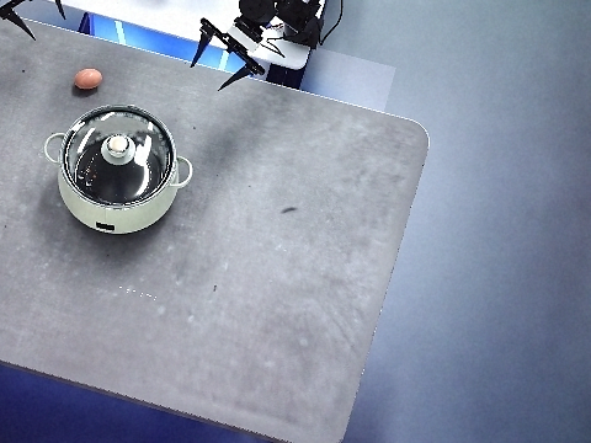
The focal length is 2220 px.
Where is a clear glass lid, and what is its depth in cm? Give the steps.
Location: (94, 153)
Edge pixels: (60, 156), (176, 156)
Size in pixels = 176 - 60 = 116 px
Real size ≈ 23.4 cm
Depth = focal length × real size / size in pixels = 2220 × 23.4 / 116 = 447.8 cm
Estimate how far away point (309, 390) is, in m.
4.463
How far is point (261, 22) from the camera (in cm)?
447.6
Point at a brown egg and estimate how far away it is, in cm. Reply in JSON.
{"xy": [81, 80], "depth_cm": 470.9}
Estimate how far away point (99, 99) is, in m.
4.733
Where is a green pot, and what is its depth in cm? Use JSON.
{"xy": [104, 223], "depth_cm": 453.3}
